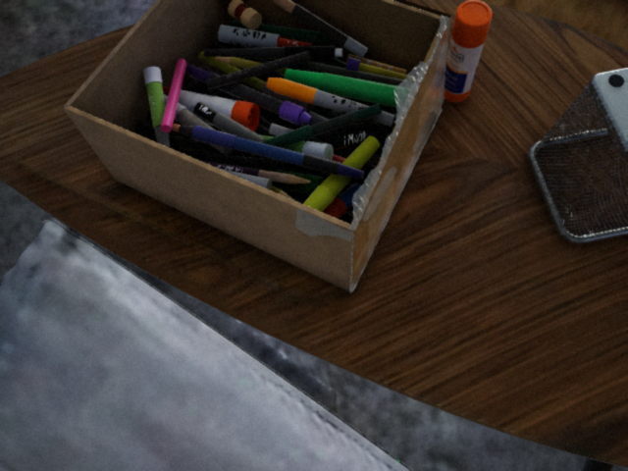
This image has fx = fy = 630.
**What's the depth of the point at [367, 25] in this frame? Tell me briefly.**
That's 51.5cm.

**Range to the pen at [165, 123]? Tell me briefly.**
Somewhere near 48.9cm.

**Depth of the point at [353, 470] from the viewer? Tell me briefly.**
77.9cm.

